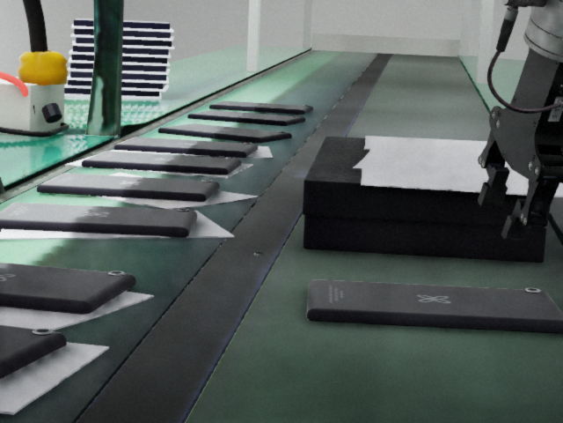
the spot at column 402, row 147 depth estimate = 5.3 feet.
the small tablet at pixel column 283, row 109 depth estimate = 9.3 feet.
the white sheet at pixel column 391, row 178 depth estimate = 4.5 feet.
the spot at column 497, row 179 depth estimate = 3.5 feet.
the spot at column 95, row 41 depth estimate = 7.2 feet.
the spot at column 101, row 33 depth estimate = 7.2 feet.
the spot at column 75, row 175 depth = 5.6 feet.
the spot at column 75, row 175 ↔ the spot at column 173, row 377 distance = 2.8 feet.
